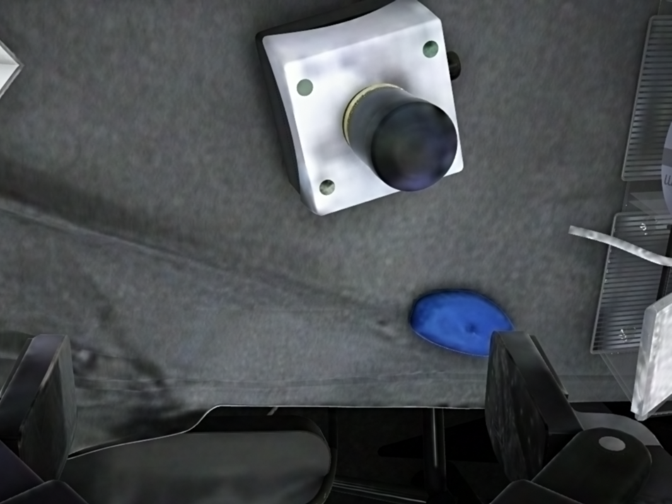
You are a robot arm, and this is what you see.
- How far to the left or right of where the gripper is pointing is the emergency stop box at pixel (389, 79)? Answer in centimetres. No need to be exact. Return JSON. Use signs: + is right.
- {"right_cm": 5}
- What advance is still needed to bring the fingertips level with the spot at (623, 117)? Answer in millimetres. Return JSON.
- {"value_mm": 316}
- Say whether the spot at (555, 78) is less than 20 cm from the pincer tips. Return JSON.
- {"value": false}
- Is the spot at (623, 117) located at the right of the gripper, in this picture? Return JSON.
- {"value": true}
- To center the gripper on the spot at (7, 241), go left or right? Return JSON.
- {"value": "left"}
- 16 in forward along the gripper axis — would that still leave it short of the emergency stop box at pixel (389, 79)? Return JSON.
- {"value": false}
